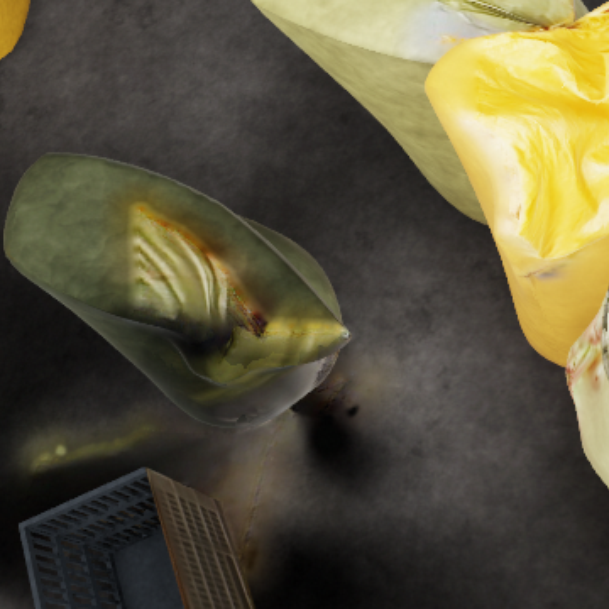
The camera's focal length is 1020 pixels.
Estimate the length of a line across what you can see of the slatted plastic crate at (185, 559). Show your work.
Physical span ≈ 39.8 cm
Edge pixels: (20, 537), (233, 537)
Span in the image = 233 - 20 = 213 px
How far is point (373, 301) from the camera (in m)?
2.003
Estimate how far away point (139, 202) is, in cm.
177.8
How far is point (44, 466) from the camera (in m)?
2.150
